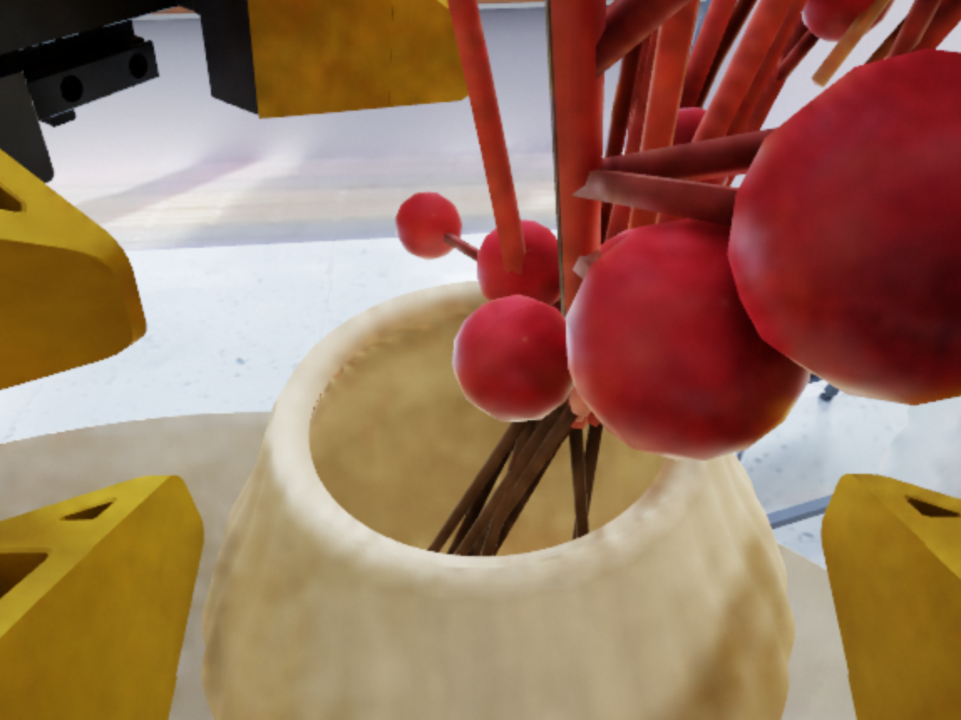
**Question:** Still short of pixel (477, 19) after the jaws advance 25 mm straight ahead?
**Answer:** No

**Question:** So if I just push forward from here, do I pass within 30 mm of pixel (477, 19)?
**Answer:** No

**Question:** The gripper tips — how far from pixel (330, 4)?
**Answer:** Roughly 118 mm

